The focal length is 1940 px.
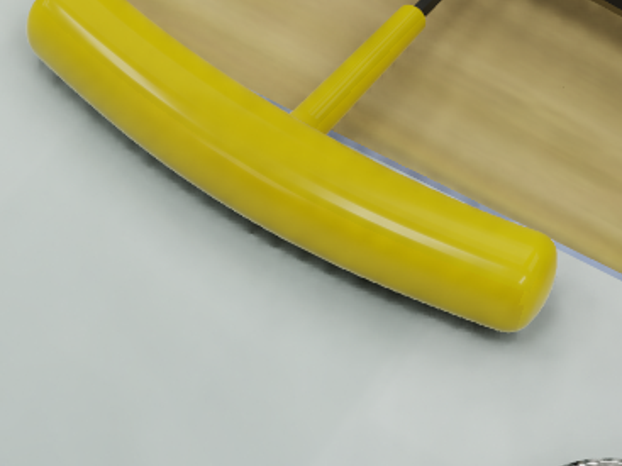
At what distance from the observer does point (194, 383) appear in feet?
0.804

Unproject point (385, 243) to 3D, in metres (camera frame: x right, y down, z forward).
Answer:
(0.009, 0.001, 0.246)

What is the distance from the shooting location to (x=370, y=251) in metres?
0.247

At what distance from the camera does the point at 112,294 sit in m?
0.252

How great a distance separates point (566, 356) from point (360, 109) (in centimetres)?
5.1

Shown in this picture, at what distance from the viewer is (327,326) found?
0.825 ft

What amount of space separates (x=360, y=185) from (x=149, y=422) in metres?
0.040

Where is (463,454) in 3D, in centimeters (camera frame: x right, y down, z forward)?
(1.9, 2.8, 24.2)

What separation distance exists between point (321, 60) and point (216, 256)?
0.042 metres

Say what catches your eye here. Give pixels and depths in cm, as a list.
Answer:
- thin yellow wrench (312,171): 24.9 cm

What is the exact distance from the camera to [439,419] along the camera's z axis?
0.245m

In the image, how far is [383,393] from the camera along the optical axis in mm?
246

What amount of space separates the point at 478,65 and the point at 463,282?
52 millimetres

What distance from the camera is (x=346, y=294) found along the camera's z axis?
25.5 cm

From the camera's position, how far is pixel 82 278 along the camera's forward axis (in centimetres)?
25.3
